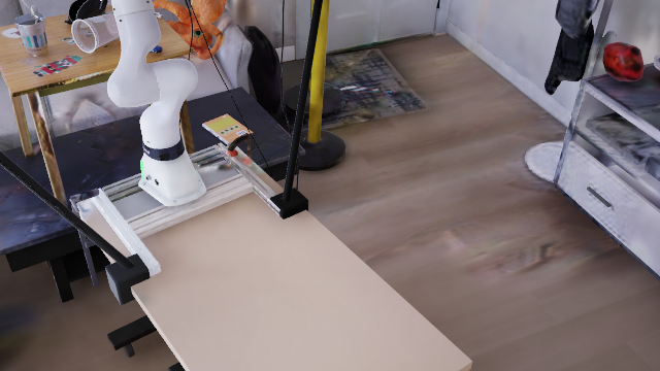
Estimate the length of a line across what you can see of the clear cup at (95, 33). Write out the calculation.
True size ≈ 10.0 cm
Opposite edges: (92, 17), (98, 47)
Size in the image = sqrt((98 - 92)^2 + (47 - 17)^2) = 31 px
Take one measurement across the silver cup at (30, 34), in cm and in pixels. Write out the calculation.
True size ≈ 14.5 cm
Opposite edges: (28, 13), (33, 56)
Size in the image = sqrt((33 - 28)^2 + (56 - 13)^2) = 43 px
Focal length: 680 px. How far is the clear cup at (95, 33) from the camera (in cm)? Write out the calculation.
Distance from the camera = focal length * true size / size in the image = 680 * 10.0 / 31 = 219.4 cm
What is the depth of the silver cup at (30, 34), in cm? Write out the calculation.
Distance from the camera = focal length * true size / size in the image = 680 * 14.5 / 43 = 229.3 cm
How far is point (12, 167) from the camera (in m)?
1.641
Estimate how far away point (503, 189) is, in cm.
334.1
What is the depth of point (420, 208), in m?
3.206
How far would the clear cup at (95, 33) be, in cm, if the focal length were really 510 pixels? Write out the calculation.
Distance from the camera = focal length * true size / size in the image = 510 * 10.0 / 31 = 164.5 cm
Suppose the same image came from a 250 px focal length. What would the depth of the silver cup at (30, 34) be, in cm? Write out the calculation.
Distance from the camera = focal length * true size / size in the image = 250 * 14.5 / 43 = 84.3 cm
